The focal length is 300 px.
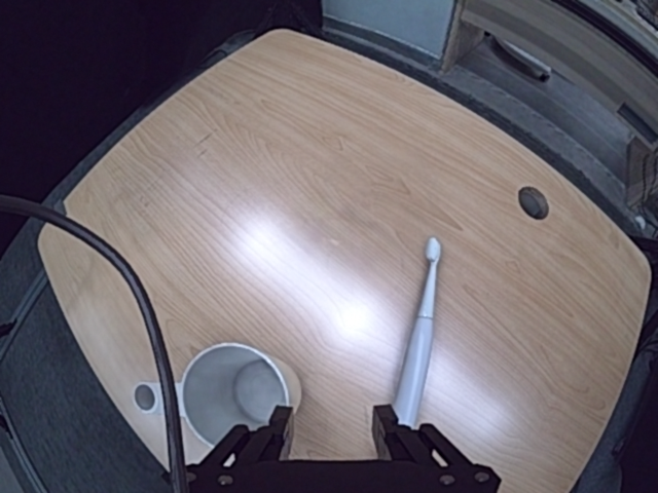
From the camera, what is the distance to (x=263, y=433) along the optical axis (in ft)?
0.319

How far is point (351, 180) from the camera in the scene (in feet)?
1.111

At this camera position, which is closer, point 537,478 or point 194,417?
point 194,417

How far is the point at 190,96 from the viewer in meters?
0.418

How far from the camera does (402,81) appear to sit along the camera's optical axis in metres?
0.406

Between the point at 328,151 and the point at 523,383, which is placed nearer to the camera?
the point at 523,383

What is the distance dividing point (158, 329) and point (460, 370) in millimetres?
277

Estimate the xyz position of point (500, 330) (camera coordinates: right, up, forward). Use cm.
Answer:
(17.4, -8.5, 26.8)

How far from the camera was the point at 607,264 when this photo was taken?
0.284 meters

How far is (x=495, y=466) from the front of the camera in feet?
0.701

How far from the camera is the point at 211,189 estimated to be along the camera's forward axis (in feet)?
1.125

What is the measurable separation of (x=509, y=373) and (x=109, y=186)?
1.825ft

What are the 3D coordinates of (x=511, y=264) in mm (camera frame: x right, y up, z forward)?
(201, -20, 293)

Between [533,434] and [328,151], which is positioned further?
[328,151]

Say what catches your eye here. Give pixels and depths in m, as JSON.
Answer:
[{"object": "white electric toothbrush", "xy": [416, 380], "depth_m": 0.234}]

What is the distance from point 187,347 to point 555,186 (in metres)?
0.492

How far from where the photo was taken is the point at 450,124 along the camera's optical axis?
0.370 m

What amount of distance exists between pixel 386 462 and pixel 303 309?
0.216 m
